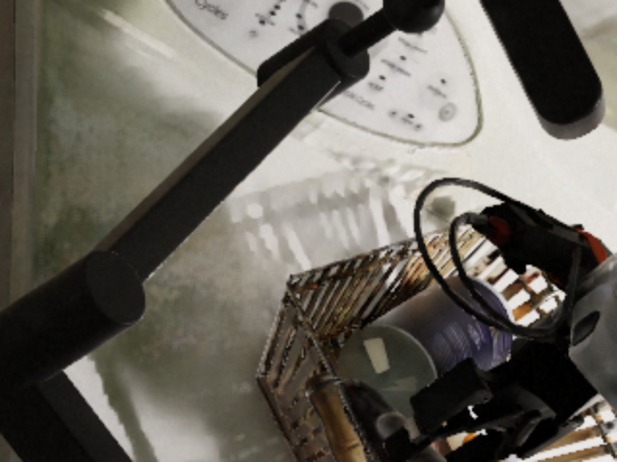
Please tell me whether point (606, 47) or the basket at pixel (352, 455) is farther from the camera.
Point (606, 47).
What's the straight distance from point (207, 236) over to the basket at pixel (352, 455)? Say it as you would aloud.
One foot.
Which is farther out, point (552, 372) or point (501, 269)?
Point (501, 269).
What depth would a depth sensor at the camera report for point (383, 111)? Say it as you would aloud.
Seven feet.
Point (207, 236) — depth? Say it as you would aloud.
Seven feet.
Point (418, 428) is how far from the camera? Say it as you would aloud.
Six feet.
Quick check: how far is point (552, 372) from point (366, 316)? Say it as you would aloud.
One foot.
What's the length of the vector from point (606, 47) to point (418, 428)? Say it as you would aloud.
Three feet.
